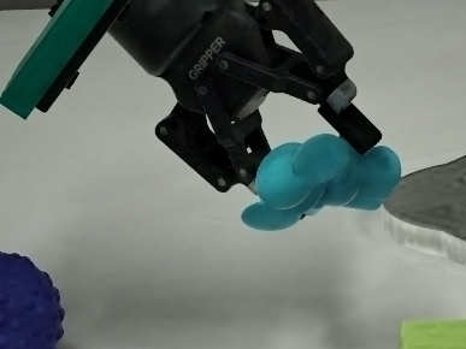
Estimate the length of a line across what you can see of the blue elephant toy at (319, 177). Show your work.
Real size ~ 9.0 cm
Edge pixels: (256, 191), (399, 161)
Size in pixels = sqrt((399 - 256)**2 + (191 - 161)**2) = 146 px
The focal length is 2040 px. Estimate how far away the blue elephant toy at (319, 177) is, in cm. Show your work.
Depth = focal length * real size / size in pixels = 2040 * 9.0 / 146 = 125.8 cm
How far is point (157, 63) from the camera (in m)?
1.188
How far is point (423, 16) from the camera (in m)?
1.970
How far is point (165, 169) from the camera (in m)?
1.600
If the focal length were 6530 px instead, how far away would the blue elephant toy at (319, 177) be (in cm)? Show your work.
Depth = focal length * real size / size in pixels = 6530 * 9.0 / 146 = 402.5 cm
